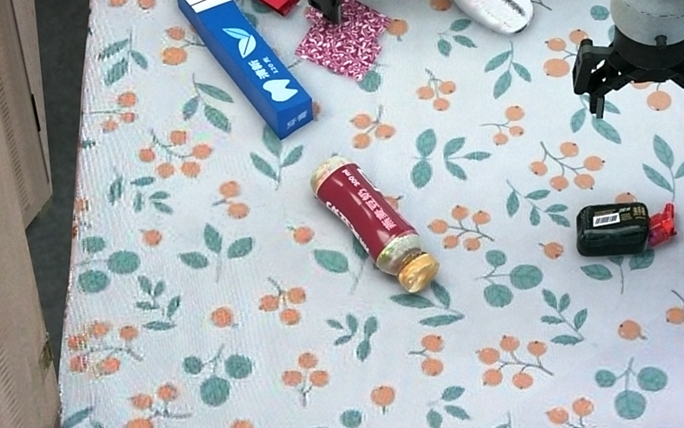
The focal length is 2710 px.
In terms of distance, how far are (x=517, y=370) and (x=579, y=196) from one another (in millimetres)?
234

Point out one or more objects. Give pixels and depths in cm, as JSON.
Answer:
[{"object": "white computer mouse", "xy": [516, 11], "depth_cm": 312.5}, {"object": "black bottle", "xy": [594, 233], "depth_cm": 294.0}, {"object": "playing card", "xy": [341, 50], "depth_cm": 311.7}]

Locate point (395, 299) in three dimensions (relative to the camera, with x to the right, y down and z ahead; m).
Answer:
(0.057, 0.093, 2.937)

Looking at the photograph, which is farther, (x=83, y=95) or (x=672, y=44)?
(x=83, y=95)

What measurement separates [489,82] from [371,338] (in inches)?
14.40

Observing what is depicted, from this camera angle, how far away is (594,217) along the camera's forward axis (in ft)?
9.671

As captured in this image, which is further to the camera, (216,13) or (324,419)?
(216,13)

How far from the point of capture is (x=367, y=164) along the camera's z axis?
303.4 centimetres

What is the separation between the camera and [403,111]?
3.072 metres

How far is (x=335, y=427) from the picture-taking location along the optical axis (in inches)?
112.29

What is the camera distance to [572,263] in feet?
9.710

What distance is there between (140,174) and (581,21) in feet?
1.788

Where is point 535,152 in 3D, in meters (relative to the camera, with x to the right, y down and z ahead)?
(0.217, -0.069, 3.041)

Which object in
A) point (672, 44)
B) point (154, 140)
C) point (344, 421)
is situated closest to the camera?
point (672, 44)

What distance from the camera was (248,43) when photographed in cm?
307.5

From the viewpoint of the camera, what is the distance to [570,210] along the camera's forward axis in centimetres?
299.7

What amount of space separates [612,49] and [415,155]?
0.473 meters

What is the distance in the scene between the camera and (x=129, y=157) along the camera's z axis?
3.039 metres
